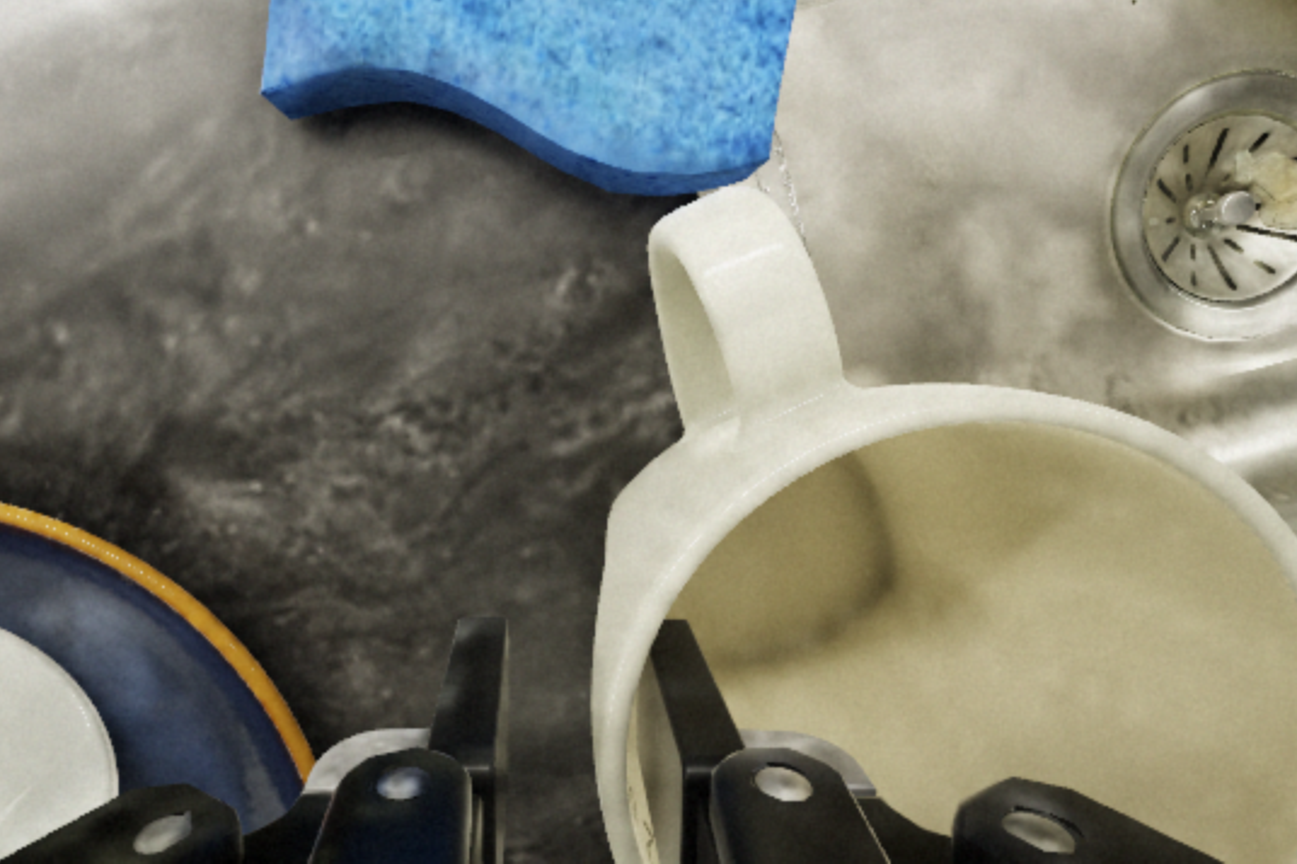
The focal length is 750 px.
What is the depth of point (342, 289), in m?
0.196
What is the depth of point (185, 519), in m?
0.205
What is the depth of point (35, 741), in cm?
19.6
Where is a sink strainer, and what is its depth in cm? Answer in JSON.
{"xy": [1237, 192], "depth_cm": 33.6}
